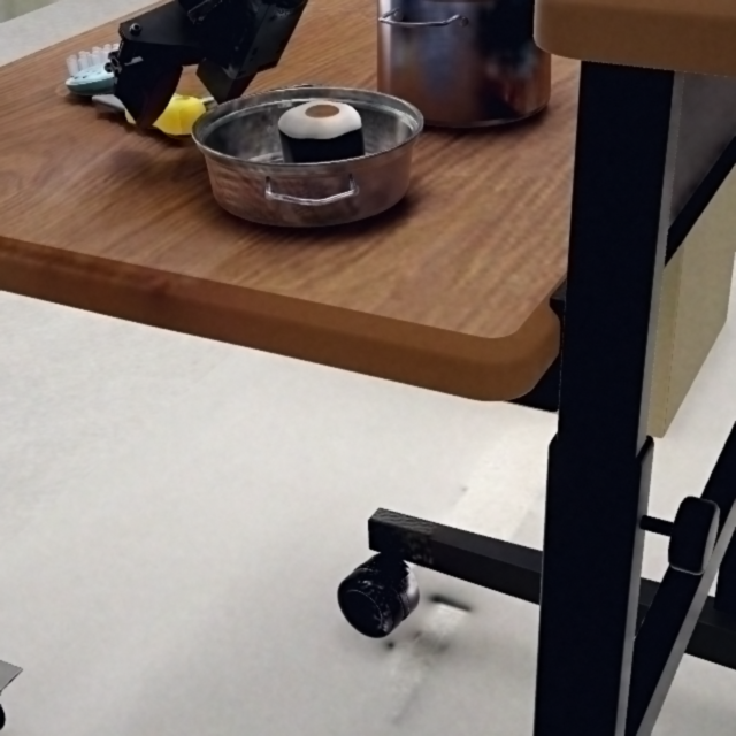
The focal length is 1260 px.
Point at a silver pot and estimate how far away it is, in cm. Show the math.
Position in the image: (247, 161)
Endpoints: (204, 154), (412, 154)
Apparent span = 412 - 204 = 208 px
Physical span: about 8.8 cm
Distance from the camera = focal length * physical span / apparent span = 1260 * 8.8 / 208 = 53.3 cm
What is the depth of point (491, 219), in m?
0.54
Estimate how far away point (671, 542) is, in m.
0.49
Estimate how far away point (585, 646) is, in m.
0.54
